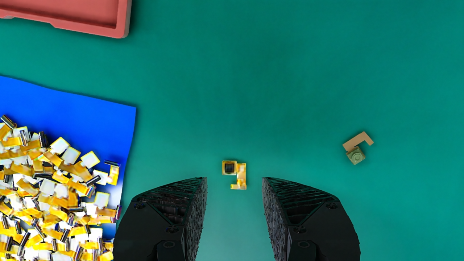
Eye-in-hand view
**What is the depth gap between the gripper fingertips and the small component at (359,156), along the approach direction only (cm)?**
1.5

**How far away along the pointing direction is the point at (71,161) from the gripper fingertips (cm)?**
1.6

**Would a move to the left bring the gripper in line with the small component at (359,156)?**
No

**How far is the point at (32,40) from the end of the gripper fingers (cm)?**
13.6

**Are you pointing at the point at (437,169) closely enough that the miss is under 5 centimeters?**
No

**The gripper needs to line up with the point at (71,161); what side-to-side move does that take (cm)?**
9.4 left

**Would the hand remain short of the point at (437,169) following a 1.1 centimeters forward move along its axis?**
Yes

